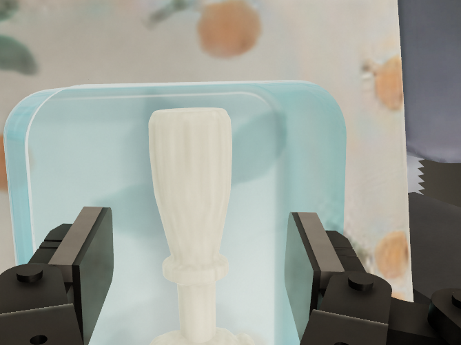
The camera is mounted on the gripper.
> Alignment to the beige toy hammer seen at (189, 134), two components please: lateral and vertical. (in mm)
left: 5 and up: 17
> tcp to the beige toy hammer seen at (189, 134) along the approach axis, how far
(in mm)
56
> What's the distance from the claw tips to point (352, 208) (mm)?
123
> In the camera on the hand, point (244, 14) is how much up or down from the gripper center line (mm)?
up: 55
> What depth would a depth sensor at the camera report for point (244, 14) (mm)?
231
